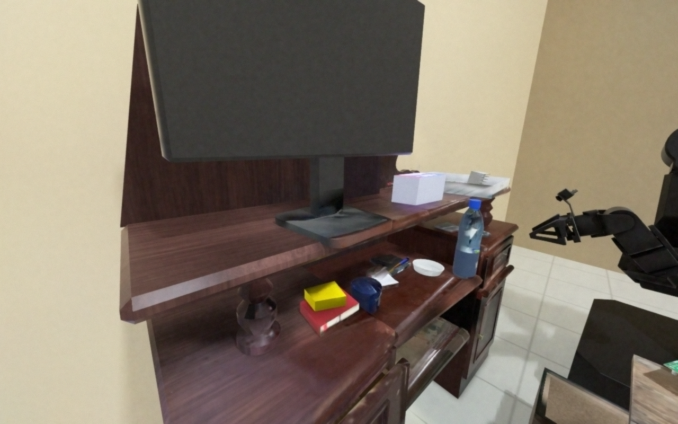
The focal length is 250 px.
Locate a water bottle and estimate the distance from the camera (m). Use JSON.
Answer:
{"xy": [471, 233], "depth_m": 0.726}

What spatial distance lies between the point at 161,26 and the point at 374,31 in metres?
0.352

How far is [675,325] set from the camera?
0.988 meters

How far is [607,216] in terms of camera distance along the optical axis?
0.613 meters

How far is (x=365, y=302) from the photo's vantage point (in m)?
0.586

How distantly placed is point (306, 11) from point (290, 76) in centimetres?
9.9

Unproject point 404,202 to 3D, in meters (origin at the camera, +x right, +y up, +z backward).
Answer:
(0.169, 0.025, -0.643)

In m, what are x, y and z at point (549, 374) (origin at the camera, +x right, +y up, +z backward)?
(0.663, -0.513, -0.792)

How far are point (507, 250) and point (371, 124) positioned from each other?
0.779m

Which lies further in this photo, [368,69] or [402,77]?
[402,77]

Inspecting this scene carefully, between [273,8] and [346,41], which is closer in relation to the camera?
[273,8]

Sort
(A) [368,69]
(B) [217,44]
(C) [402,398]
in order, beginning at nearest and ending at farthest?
1. (B) [217,44]
2. (C) [402,398]
3. (A) [368,69]

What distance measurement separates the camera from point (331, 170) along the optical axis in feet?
1.560

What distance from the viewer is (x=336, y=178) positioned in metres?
0.486

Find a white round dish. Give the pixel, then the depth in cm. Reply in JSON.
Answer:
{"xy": [420, 265], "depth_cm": 83.3}

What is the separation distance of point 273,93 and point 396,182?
1.268 feet

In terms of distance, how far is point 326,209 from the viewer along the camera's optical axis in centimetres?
48.6

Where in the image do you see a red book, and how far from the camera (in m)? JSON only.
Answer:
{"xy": [331, 320], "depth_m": 0.425}

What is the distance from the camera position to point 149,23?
0.268 meters

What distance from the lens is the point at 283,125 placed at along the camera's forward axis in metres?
0.388
